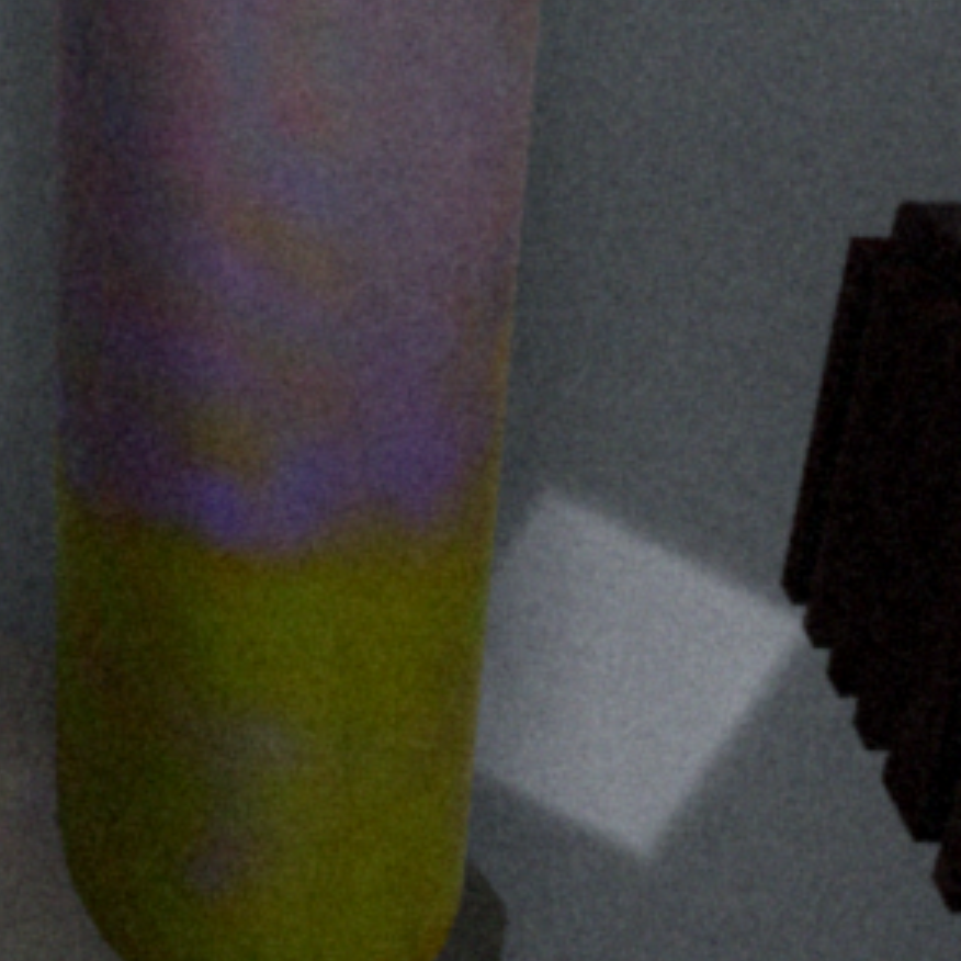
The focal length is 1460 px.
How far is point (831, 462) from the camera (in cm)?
7.4
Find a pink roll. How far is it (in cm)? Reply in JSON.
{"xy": [287, 580], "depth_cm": 9.0}
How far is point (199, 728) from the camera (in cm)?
9.4
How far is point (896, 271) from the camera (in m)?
0.067
